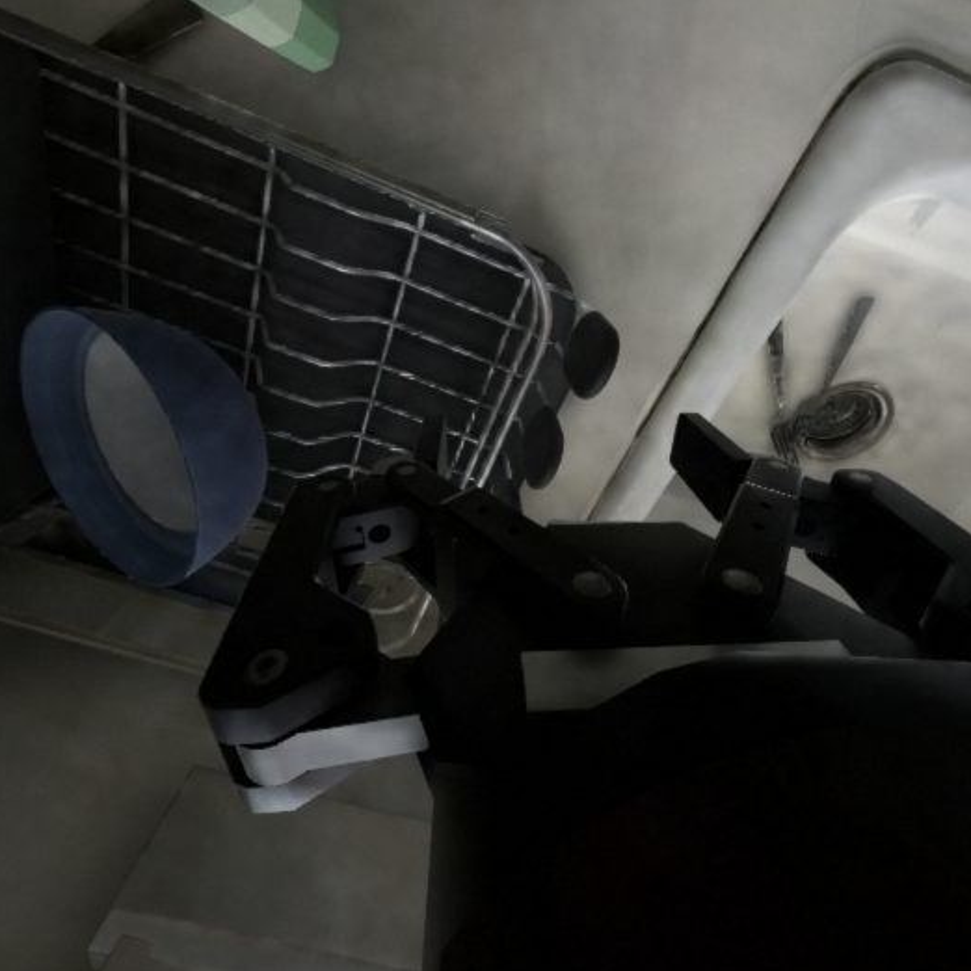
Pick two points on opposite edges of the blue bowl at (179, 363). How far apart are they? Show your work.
Physical size ≈ 16.0 cm
Edges: (60, 305), (222, 548)
Size in the image = sqrt((222 - 60)^2 + (548 - 305)^2) = 292 px
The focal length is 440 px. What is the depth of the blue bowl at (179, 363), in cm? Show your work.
Depth = focal length * physical size / size in the image = 440 * 16.0 / 292 = 24.1 cm
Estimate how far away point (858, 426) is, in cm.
58.1
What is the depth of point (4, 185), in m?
0.24
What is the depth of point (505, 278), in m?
0.30
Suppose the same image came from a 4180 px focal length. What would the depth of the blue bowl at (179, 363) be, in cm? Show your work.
Depth = focal length * physical size / size in the image = 4180 * 16.0 / 292 = 229.0 cm
